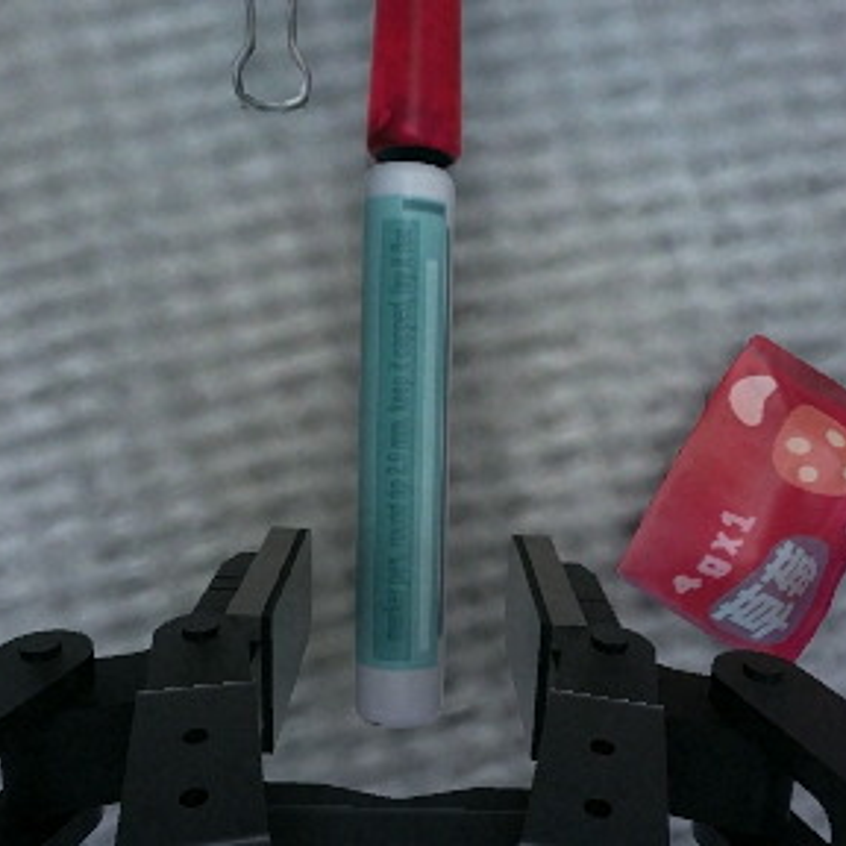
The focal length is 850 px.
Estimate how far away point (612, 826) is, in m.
0.07
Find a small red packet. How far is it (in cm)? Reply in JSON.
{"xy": [791, 462], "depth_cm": 16.1}
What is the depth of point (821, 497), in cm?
16.1
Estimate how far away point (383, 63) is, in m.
0.15
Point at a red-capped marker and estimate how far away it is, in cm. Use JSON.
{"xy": [418, 257], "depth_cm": 15.2}
